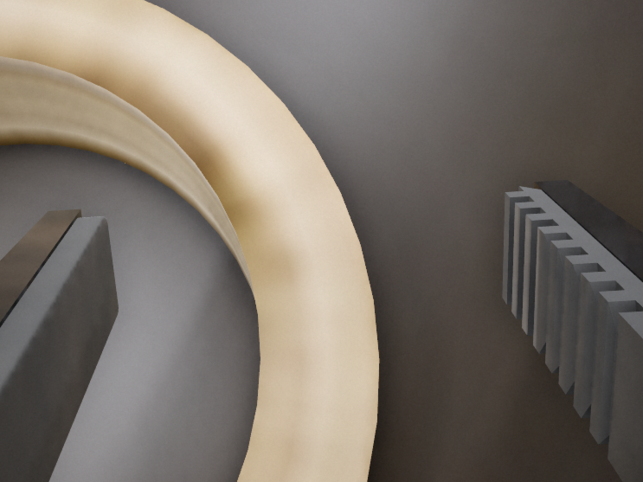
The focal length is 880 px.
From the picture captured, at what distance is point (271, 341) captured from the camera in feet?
0.32

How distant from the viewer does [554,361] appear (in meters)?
0.08

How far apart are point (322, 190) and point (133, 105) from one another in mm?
25

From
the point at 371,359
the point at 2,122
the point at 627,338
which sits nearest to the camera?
the point at 627,338

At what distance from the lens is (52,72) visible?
0.11m

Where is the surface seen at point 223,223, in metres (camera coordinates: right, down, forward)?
(-0.013, -0.002, 0.115)

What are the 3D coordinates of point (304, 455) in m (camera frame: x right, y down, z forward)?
(-0.002, 0.023, 0.094)

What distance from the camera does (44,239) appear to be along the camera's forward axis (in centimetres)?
8.5

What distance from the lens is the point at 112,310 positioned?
0.09 m

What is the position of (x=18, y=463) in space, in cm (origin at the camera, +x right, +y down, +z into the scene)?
(-2.1, 1.5, 5.9)

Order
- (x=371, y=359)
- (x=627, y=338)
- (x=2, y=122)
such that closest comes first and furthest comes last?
1. (x=627, y=338)
2. (x=371, y=359)
3. (x=2, y=122)

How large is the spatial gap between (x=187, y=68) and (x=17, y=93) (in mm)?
27

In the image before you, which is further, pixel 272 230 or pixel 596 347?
pixel 272 230

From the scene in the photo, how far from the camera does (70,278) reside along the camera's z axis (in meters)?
0.08

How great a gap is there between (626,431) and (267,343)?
0.144ft

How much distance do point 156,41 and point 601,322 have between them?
0.216 feet

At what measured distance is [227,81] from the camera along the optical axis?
0.350 feet

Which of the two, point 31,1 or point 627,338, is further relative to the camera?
point 31,1

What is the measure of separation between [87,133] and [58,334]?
61mm

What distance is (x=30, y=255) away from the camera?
80mm

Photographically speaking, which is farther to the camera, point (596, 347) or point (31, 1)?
point (31, 1)

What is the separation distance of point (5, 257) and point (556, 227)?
5.1cm

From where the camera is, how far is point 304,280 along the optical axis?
100 millimetres
